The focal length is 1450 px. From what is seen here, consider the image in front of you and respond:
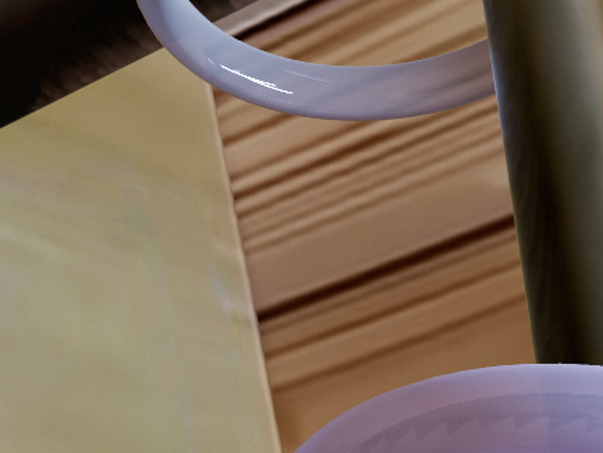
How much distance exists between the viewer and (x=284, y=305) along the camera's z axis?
2.059ft

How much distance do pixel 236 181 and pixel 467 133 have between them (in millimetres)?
119

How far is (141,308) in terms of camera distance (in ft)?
1.765

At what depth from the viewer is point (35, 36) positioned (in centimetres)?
23.2

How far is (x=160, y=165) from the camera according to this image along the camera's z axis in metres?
0.586

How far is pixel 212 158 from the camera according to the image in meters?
0.627

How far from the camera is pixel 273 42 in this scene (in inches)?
25.91

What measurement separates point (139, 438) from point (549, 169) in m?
0.368

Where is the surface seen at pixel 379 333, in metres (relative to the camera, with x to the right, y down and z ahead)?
(0.032, 0.044, 0.597)

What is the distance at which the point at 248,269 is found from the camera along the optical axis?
64.3 cm

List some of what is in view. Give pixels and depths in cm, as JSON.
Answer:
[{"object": "lavender bangle bracelet", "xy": [588, 417], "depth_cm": 11.7}, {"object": "translucent pale lavender bangle", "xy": [451, 85], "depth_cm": 22.1}]

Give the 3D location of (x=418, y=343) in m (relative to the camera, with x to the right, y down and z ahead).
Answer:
(0.047, 0.047, 0.585)

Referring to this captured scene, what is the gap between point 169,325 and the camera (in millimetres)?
550
